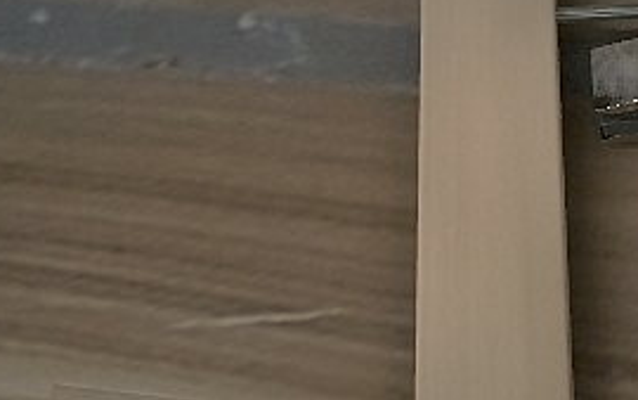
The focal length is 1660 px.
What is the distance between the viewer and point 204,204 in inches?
13.14

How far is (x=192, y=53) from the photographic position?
357mm

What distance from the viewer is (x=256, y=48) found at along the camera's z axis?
356 mm

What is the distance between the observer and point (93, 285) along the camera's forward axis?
32.5 cm

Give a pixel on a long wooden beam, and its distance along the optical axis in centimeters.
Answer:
(497, 36), 33.3 centimeters

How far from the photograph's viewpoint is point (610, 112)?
0.323 meters

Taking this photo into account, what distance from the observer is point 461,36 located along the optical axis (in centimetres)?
33.4

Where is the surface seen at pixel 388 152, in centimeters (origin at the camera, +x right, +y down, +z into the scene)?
(1.4, -1.0, 33.7)

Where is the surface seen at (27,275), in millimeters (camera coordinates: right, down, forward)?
(-56, 15, 328)

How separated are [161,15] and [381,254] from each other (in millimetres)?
80

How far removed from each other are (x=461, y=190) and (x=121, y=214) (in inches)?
2.74

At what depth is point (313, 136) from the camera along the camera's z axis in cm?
34.1

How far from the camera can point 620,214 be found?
0.322 metres
